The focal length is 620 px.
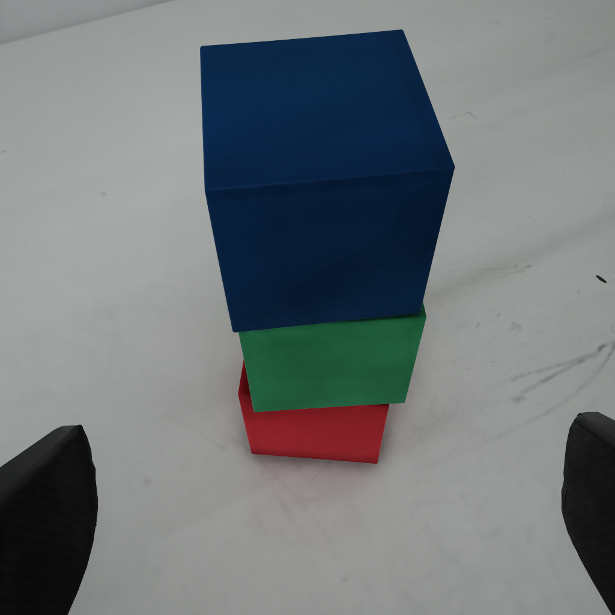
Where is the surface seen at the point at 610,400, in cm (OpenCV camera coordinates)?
(12.6, 3.9, 25.8)

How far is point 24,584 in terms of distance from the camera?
3.62 inches

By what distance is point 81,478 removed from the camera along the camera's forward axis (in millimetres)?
112

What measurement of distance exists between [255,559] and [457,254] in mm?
171

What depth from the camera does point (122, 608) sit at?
0.21 metres

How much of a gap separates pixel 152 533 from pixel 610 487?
17.5cm

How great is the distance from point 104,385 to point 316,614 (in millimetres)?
126

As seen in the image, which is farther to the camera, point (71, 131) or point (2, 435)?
point (71, 131)

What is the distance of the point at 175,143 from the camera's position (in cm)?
35.8

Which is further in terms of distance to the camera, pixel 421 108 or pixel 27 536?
pixel 421 108

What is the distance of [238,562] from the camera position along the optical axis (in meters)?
0.22

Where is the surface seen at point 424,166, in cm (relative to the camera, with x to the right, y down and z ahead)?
(2.3, -2.8, 12.3)

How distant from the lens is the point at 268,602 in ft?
0.70

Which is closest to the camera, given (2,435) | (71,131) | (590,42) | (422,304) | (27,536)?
(27,536)

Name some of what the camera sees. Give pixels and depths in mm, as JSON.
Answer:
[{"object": "green cube", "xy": [378, 360], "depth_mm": 179}, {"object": "blue cube", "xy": [319, 124], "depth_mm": 131}]

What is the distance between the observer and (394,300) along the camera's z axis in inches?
6.18

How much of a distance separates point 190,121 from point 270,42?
23.4cm

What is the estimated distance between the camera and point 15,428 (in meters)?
0.25
